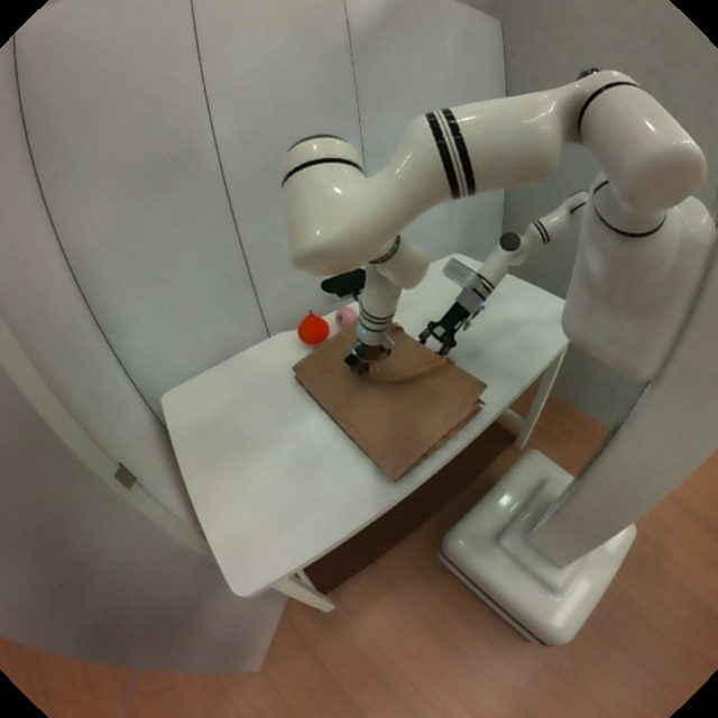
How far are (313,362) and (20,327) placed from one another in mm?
611

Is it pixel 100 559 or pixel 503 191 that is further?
pixel 503 191

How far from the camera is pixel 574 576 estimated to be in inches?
26.02

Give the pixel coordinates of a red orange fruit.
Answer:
[316,328]

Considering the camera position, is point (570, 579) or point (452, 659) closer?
point (570, 579)

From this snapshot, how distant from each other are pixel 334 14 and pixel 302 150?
79.6 cm

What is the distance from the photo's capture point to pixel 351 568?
105.6cm

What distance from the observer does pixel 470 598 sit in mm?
910

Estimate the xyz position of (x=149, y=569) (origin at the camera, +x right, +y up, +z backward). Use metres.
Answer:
(-0.368, -0.370, -0.407)

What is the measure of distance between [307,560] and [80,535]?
36.0 centimetres

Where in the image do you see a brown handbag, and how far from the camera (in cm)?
[420,410], 61.9 cm

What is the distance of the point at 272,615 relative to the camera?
2.799 ft

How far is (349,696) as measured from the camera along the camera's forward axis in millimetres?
675

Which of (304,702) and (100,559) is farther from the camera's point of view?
(304,702)

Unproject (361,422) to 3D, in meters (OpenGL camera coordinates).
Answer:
(0.006, -0.126, -0.643)

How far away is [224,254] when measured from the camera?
731 mm

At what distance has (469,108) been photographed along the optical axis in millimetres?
166

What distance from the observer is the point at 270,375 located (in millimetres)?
812

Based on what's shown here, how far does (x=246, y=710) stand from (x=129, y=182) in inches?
63.42
